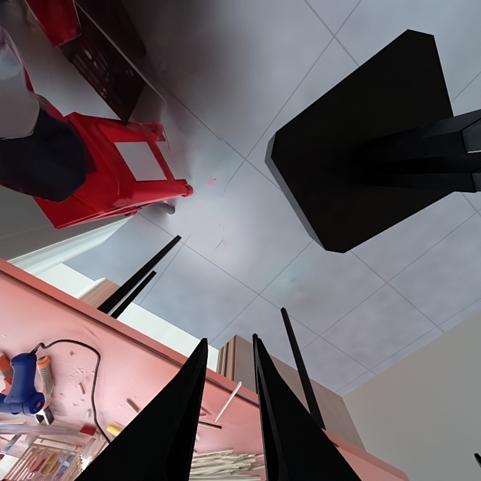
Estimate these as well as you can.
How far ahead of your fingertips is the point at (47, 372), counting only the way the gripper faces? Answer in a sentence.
The forward offset of the point at (47, 372) from the gripper's fingertips along the gripper's axis is 12.5cm.
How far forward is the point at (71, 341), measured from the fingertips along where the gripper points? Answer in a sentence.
Counting only the direction the gripper points, the point at (71, 341) is ahead of the jaw tips by 12.5cm.
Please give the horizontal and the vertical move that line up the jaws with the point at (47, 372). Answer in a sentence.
Centering the claw on the point at (47, 372) means moving it 34.1cm left and 22.4cm down.
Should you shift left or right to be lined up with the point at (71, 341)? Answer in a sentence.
Horizontally, the point at (71, 341) is offset from the gripper to the left.
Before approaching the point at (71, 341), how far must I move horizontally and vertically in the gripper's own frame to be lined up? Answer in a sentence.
To line the gripper up with the point at (71, 341) in its own frame, it should move 27.2cm left and 14.6cm down.
